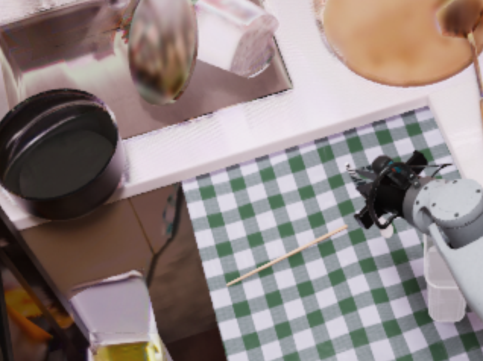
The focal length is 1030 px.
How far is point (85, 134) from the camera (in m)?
1.98
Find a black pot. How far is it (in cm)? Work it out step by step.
Position in the image: (58, 163)
Edge pixels: (29, 97), (88, 214)
Size in pixels = √((88 - 29)² + (214 - 97)²) = 131 px
Physical size ≈ 24.9 cm
Distance = focal length · physical size / size in pixels = 1030 · 24.9 / 131 = 195.8 cm
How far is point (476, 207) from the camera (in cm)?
134.9
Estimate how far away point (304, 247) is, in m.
1.86
